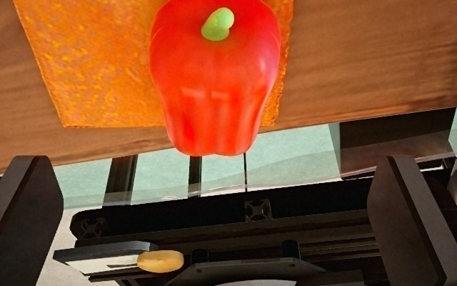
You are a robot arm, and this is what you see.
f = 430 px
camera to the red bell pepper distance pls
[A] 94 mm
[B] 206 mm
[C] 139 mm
[C] 139 mm
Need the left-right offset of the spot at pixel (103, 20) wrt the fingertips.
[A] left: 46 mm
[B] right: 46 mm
[A] left: 46 mm
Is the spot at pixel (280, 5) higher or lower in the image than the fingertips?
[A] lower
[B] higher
[B] higher
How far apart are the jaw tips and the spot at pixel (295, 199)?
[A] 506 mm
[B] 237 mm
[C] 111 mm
[B] 237 mm
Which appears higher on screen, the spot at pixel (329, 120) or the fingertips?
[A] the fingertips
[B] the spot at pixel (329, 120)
[B] the spot at pixel (329, 120)
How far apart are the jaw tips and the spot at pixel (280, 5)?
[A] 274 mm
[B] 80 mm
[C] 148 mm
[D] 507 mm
[B] 80 mm
